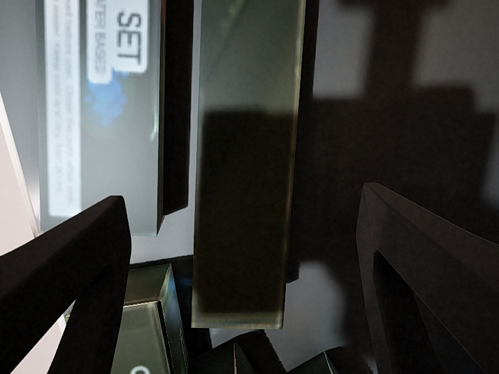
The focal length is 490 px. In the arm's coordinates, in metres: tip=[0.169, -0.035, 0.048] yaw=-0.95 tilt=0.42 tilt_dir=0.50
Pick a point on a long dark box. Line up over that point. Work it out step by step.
Long dark box: at (254, 297)
Where the gripper would land: (235, 165)
Gap right in the image: about 0.006 m
Gap up in the image: about -0.050 m
Image right, in the arm's axes = (cos(yaw), sin(yaw)) = (cos(-0.95), sin(-0.95)) = (0.582, -0.813)
Image up, in the arm's axes = (-sin(yaw), cos(yaw)) = (0.813, 0.582)
Move = gap right * image right + gap up * image up = 0.006 * (0.582, -0.813) + (-0.050) * (0.813, 0.582) = (-0.037, -0.034) m
Target = tip + move = (0.169, -0.035) + (-0.037, -0.034) = (0.132, -0.069) m
Length of the move = sqrt((-0.037)^2 + (-0.034)^2) = 0.050 m
Lined up before moving (within 0.02 m)? 0.050 >= 0.02, so no
